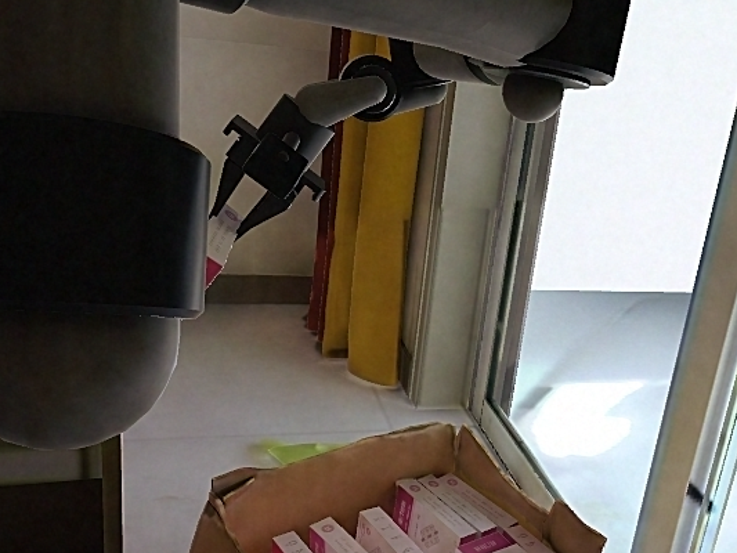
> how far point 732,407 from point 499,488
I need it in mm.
311
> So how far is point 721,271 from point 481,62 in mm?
614
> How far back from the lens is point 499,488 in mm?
1016
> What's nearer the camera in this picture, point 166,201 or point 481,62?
point 166,201
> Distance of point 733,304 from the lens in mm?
926
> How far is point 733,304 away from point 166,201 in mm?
822
